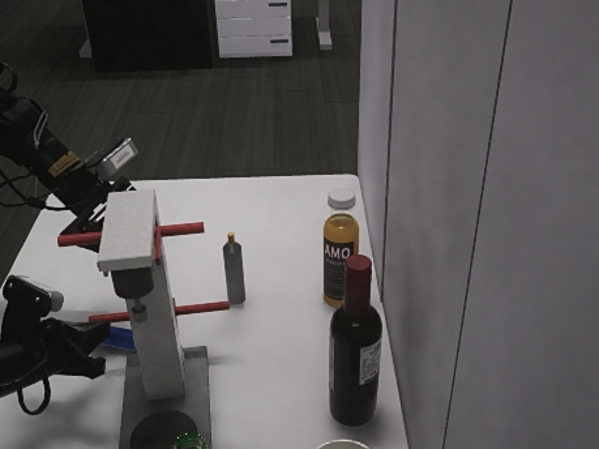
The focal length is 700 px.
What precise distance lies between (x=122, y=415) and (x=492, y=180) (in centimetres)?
61.5

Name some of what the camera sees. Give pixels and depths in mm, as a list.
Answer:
- grey cylinder (234,274): 1044 mm
- dark wine bottle (349,402): 851 mm
- grey machine (136,244): 681 mm
- white bottle cap (342,202): 964 mm

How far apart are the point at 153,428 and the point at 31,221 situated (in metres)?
2.005

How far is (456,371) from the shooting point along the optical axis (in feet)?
1.895

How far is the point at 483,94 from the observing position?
469mm

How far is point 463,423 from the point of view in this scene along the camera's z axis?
560mm

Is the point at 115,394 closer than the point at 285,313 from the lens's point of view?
Yes

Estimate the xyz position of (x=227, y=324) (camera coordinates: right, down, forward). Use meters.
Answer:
(-0.106, 0.148, 1.043)

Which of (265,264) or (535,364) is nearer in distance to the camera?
(535,364)

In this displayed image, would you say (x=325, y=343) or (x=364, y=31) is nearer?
(x=325, y=343)

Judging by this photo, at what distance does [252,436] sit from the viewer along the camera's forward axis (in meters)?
0.872

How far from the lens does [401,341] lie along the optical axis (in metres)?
0.885

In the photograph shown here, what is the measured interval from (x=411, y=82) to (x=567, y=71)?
1.363 feet

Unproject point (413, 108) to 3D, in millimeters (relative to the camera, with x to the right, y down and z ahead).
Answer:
(120, -122, 739)

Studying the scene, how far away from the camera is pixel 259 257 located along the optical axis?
117.8 cm

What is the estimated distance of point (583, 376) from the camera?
0.329 metres

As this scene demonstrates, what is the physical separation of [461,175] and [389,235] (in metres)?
0.427

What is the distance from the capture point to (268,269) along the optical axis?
1151 mm
